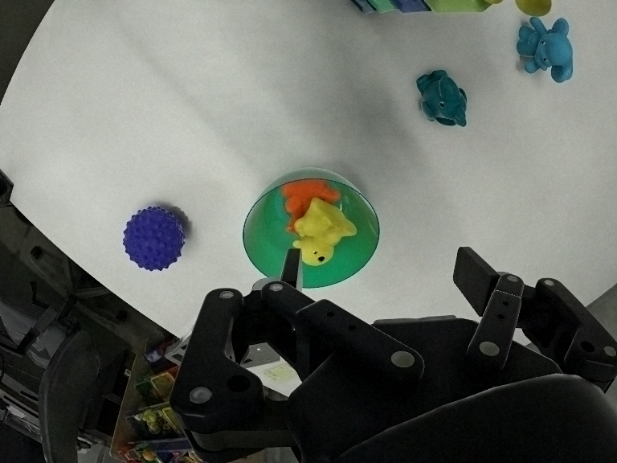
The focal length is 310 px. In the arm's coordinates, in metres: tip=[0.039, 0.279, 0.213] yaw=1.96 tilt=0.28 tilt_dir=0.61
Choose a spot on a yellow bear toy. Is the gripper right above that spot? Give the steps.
Yellow bear toy: at (313, 245)
Where the gripper would land: (333, 130)
Error right in the picture ≈ -0.029 m
Error up in the picture ≈ -0.117 m
Picture right, in the arm's axes = (cos(yaw), sin(yaw)) = (cos(1.96), sin(1.96)) = (-0.379, 0.925)
Picture up, in the arm's axes = (-sin(yaw), cos(yaw)) = (-0.925, -0.379)
Move = error right × picture right + error up × picture up = -0.029 × (-0.379, 0.925) + (-0.117) × (-0.925, -0.379) = (0.119, 0.018) m
Target = tip + move = (0.039, 0.279) + (0.119, 0.018) = (0.158, 0.297) m
Length of the move = √(0.119² + 0.018²) = 0.120 m
Lined up (within 0.02 m)? 0.120 ≥ 0.02, so no
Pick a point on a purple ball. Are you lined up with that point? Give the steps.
Purple ball: at (160, 243)
Where the gripper would land: (333, 130)
Error right in the picture ≈ -0.216 m
Error up in the picture ≈ -0.100 m
Picture right, in the arm's axes = (cos(yaw), sin(yaw)) = (cos(1.96), sin(1.96)) = (-0.379, 0.925)
Picture up, in the arm's axes = (-sin(yaw), cos(yaw)) = (-0.925, -0.379)
Move = error right × picture right + error up × picture up = -0.216 × (-0.379, 0.925) + (-0.100) × (-0.925, -0.379) = (0.174, -0.162) m
Target = tip + move = (0.039, 0.279) + (0.174, -0.162) = (0.213, 0.117) m
Length of the move = √(0.174² + (-0.162)²) = 0.238 m
Lined up (within 0.02 m)? 0.238 ≥ 0.02, so no
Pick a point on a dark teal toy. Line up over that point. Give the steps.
Dark teal toy: at (436, 96)
Where the gripper would land: (333, 130)
Error right in the picture ≈ 0.105 m
Error up in the picture ≈ 0.054 m
Picture right, in the arm's axes = (cos(yaw), sin(yaw)) = (cos(1.96), sin(1.96)) = (-0.379, 0.925)
Picture up, in the arm's axes = (-sin(yaw), cos(yaw)) = (-0.925, -0.379)
Move = error right × picture right + error up × picture up = 0.105 × (-0.379, 0.925) + 0.054 × (-0.925, -0.379) = (-0.090, 0.077) m
Target = tip + move = (0.039, 0.279) + (-0.090, 0.077) = (-0.051, 0.356) m
Length of the move = √((-0.090)² + 0.077²) = 0.118 m
Already lined up (within 0.02 m)? 0.118 ≥ 0.02, so no
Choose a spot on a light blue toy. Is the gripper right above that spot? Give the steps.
Light blue toy: at (550, 49)
Where the gripper would land: (333, 130)
Error right in the picture ≈ 0.229 m
Error up in the picture ≈ 0.134 m
Picture right, in the arm's axes = (cos(yaw), sin(yaw)) = (cos(1.96), sin(1.96)) = (-0.379, 0.925)
Picture up, in the arm's axes = (-sin(yaw), cos(yaw)) = (-0.925, -0.379)
Move = error right × picture right + error up × picture up = 0.229 × (-0.379, 0.925) + 0.134 × (-0.925, -0.379) = (-0.211, 0.161) m
Target = tip + move = (0.039, 0.279) + (-0.211, 0.161) = (-0.172, 0.440) m
Length of the move = √((-0.211)² + 0.161²) = 0.265 m
Lined up (within 0.02 m)? 0.265 ≥ 0.02, so no
